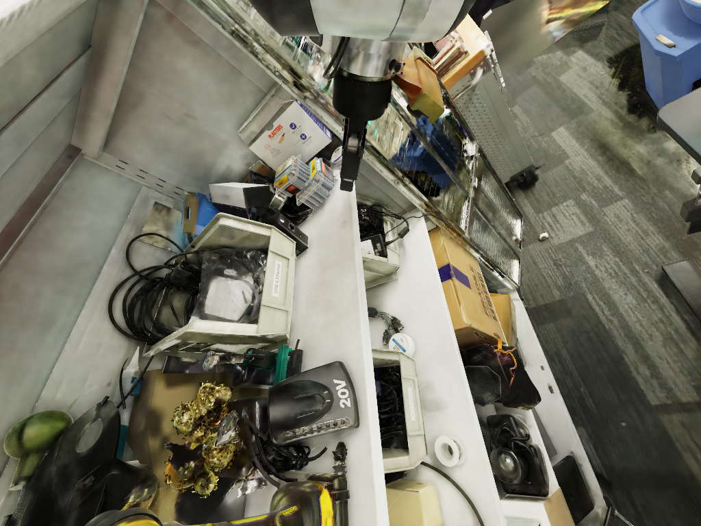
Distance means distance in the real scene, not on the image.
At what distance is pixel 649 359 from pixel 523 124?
5.007 feet

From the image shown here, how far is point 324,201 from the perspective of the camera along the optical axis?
0.581 m

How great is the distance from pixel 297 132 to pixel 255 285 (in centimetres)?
31.9

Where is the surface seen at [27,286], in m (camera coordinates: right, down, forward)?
(-0.534, 0.039, 0.441)

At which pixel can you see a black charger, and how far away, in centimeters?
(294, 405), 34.9 centimeters

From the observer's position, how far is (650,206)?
1238 millimetres

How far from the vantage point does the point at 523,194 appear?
1.663 metres

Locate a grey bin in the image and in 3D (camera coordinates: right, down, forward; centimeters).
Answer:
(411, 395), at (12.8, 27.7, 56.0)

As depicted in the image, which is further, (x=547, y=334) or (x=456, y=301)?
(x=547, y=334)

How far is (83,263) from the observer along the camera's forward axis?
0.506 m

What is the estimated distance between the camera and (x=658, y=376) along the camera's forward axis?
1.051 m

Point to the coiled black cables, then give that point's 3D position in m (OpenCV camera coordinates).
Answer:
(189, 274), at (-0.340, 0.025, 0.566)

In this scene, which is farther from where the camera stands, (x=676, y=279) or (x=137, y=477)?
(x=676, y=279)

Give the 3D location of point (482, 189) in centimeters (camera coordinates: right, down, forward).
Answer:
(52.6, -29.2, 106.1)

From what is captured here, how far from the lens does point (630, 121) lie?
1407 millimetres

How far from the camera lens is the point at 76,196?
0.538 meters

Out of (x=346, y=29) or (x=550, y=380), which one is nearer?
(x=346, y=29)

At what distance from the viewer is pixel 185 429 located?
0.334 m

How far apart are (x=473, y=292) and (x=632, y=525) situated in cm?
92.3

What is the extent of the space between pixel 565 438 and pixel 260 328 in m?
1.293
